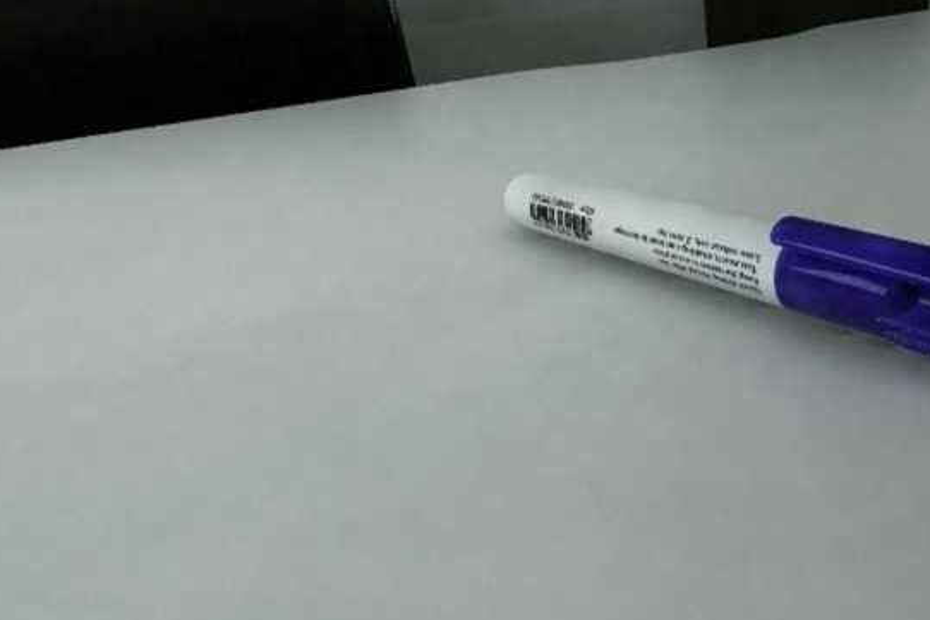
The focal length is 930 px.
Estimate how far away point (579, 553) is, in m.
0.11
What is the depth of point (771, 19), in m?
1.06
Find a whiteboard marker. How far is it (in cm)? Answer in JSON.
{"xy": [603, 220], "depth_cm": 20.5}
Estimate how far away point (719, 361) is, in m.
0.16
